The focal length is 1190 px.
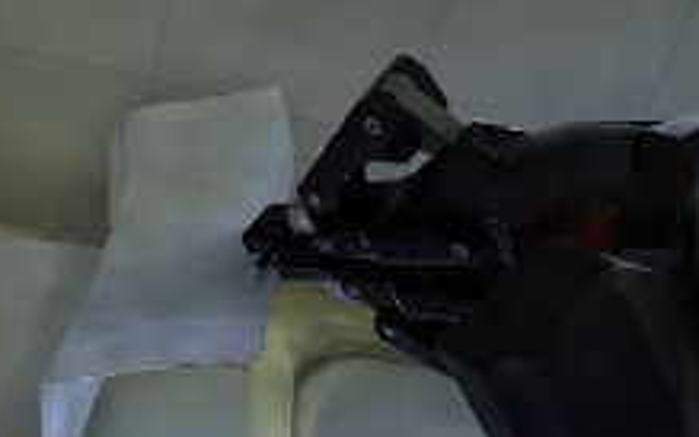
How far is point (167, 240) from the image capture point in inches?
17.72

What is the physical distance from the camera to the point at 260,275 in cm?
42.5

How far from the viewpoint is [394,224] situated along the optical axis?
37.9 centimetres

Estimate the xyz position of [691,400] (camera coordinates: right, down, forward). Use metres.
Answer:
(0.078, 0.041, 0.278)

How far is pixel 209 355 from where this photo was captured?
1.253ft

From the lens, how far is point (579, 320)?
0.798ft

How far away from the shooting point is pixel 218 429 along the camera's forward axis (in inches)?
20.06

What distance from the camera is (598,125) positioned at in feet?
1.106

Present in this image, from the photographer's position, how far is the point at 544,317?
0.242 metres

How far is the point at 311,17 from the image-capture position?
1.760 ft
